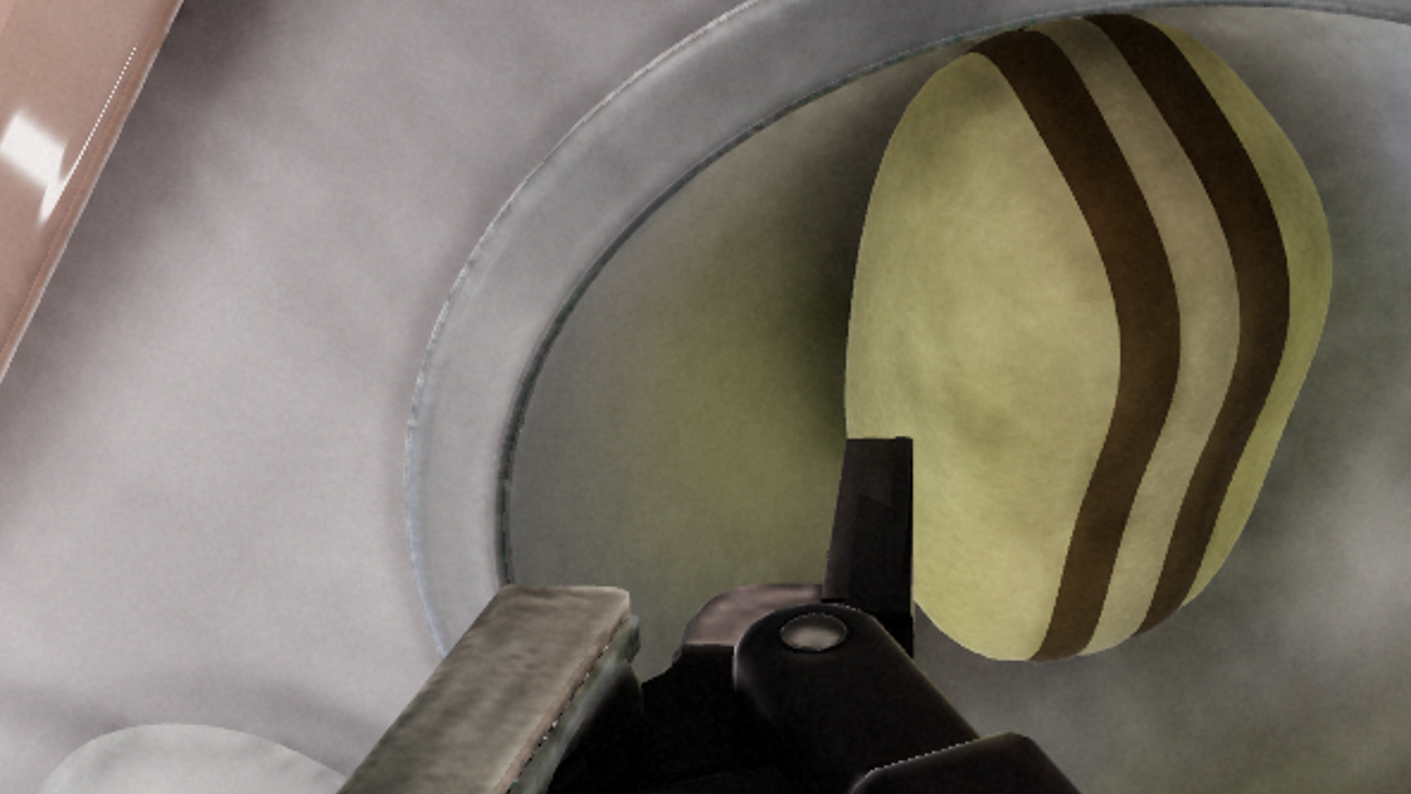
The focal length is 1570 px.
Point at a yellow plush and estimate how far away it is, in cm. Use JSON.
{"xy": [1083, 313], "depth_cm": 15.9}
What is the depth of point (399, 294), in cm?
15.3
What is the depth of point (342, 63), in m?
0.139
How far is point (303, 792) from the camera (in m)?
0.189
